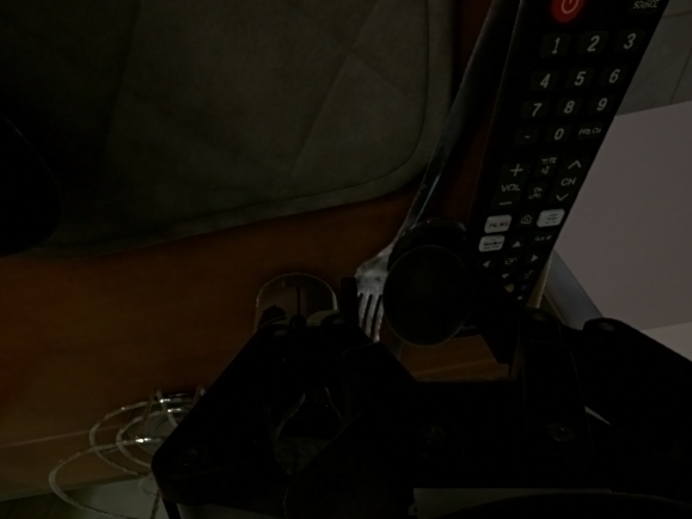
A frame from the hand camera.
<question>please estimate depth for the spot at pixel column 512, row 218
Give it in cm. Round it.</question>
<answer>16 centimeters</answer>
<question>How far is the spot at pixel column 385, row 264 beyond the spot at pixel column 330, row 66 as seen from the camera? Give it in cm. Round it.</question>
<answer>6 centimeters</answer>
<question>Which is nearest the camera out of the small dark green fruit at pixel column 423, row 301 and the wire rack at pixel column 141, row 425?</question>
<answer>The small dark green fruit</answer>
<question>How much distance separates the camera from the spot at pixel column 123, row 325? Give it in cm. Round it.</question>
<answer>22 centimeters</answer>
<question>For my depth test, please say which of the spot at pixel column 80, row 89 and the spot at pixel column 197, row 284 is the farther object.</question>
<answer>The spot at pixel column 197, row 284</answer>
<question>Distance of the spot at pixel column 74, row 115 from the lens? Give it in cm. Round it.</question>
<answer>14 centimeters</answer>
